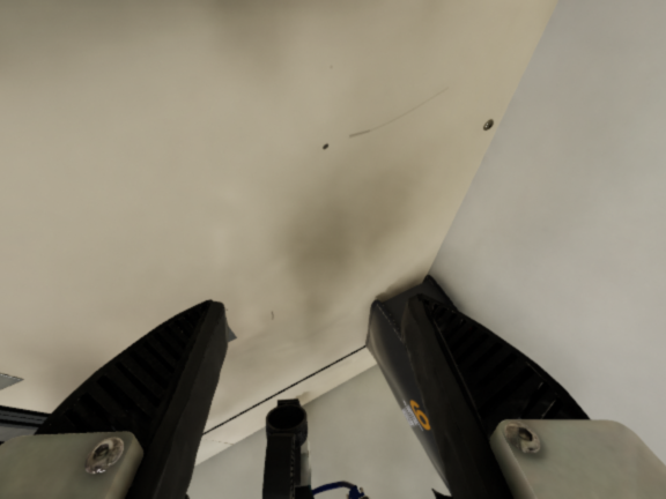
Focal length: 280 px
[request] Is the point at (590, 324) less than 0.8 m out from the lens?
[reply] yes
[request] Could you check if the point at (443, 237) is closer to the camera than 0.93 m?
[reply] yes
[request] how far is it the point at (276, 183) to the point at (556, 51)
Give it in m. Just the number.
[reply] 0.279
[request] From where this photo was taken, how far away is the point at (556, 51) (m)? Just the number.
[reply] 0.263
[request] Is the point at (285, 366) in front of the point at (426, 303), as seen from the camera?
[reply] no
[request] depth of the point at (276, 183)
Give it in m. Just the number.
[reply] 0.237
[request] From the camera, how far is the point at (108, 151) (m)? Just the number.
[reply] 0.160
